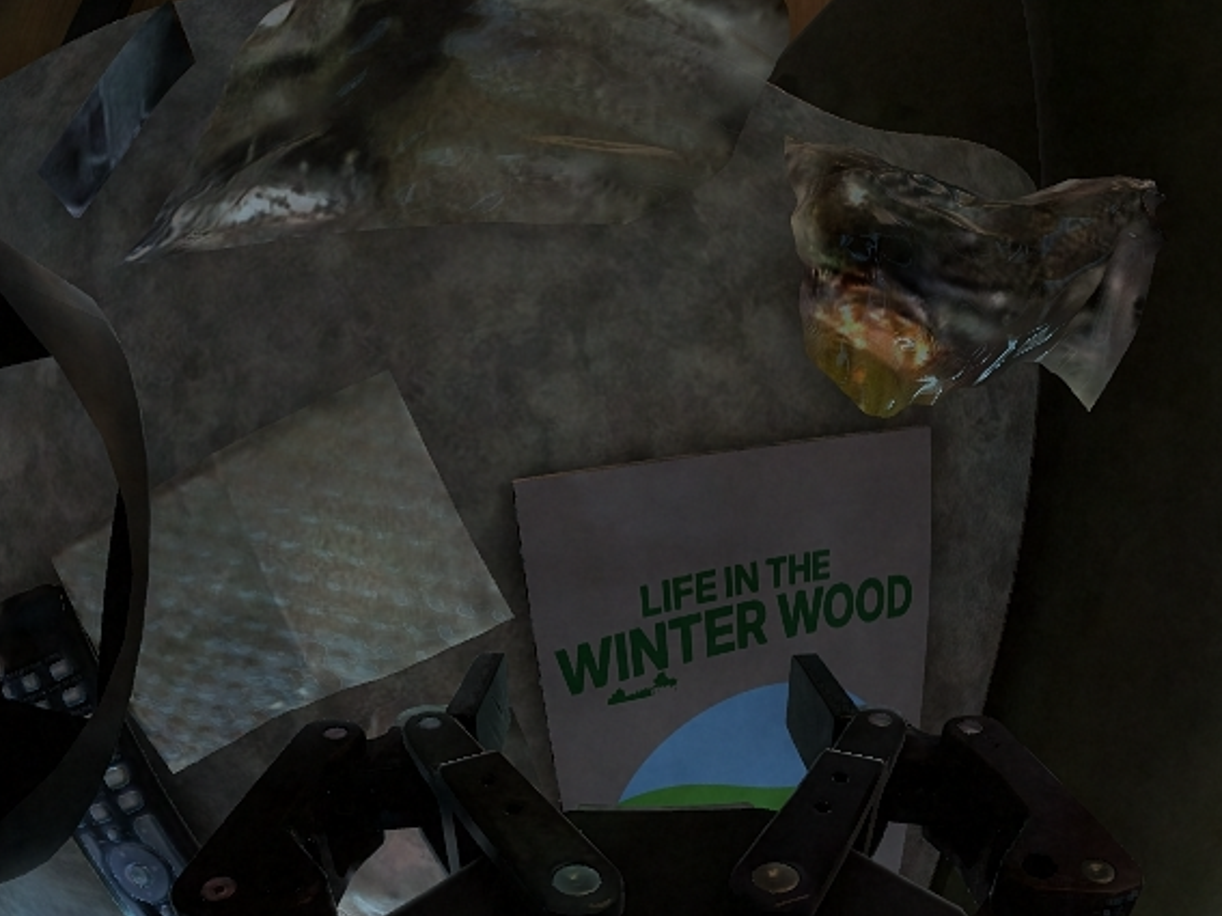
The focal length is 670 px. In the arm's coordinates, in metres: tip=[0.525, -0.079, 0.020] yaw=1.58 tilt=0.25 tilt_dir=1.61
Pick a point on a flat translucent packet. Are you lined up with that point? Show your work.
Flat translucent packet: pixel (380, 550)
Spot straight below the gripper: (617, 632)
Gap right in the picture ~ -0.072 m
Gap up in the picture ~ 0.032 m
Picture right, in the arm's axes = (cos(yaw), sin(yaw)) = (cos(1.58), sin(1.58)) = (-0.009, 1.000)
Picture up, in the arm's axes = (-sin(yaw), cos(yaw)) = (-1.000, -0.009)
Move = gap right * picture right + gap up * picture up = -0.072 * (-0.009, 1.000) + 0.032 * (-1.000, -0.009) = (-0.031, -0.072) m
New position = tip + move = (0.525, -0.079) + (-0.031, -0.072) = (0.494, -0.151) m
Distance to move = sqrt((-0.031)**2 + (-0.072)**2) = 0.078 m
Lined up (within 0.02 m)? 0.078 >= 0.02, so no
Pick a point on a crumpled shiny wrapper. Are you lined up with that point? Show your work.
Crumpled shiny wrapper: pixel (1003, 279)
Spot straight below the gripper: (617, 632)
Gap right in the picture ~ 0.118 m
Gap up in the picture ~ 0.117 m
Picture right, in the arm's axes = (cos(yaw), sin(yaw)) = (cos(1.58), sin(1.58)) = (-0.009, 1.000)
Picture up, in the arm's axes = (-sin(yaw), cos(yaw)) = (-1.000, -0.009)
Move = gap right * picture right + gap up * picture up = 0.118 * (-0.009, 1.000) + 0.117 * (-1.000, -0.009) = (-0.118, 0.117) m
New position = tip + move = (0.525, -0.079) + (-0.118, 0.117) = (0.407, 0.038) m
Distance to move = sqrt((-0.118)**2 + 0.117**2) = 0.166 m
Lined up (within 0.02 m)? 0.166 >= 0.02, so no
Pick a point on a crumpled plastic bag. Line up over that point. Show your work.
Crumpled plastic bag: pixel (371, 100)
Spot straight below the gripper: (617, 632)
Gap right in the picture ~ -0.073 m
Gap up in the picture ~ 0.161 m
Picture right, in the arm's axes = (cos(yaw), sin(yaw)) = (cos(1.58), sin(1.58)) = (-0.009, 1.000)
Picture up, in the arm's axes = (-sin(yaw), cos(yaw)) = (-1.000, -0.009)
Move = gap right * picture right + gap up * picture up = -0.073 * (-0.009, 1.000) + 0.161 * (-1.000, -0.009) = (-0.160, -0.074) m
New position = tip + move = (0.525, -0.079) + (-0.160, -0.074) = (0.365, -0.153) m
Distance to move = sqrt((-0.160)**2 + (-0.074)**2) = 0.176 m
Lined up before moving (within 0.02 m)? 0.176 >= 0.02, so no
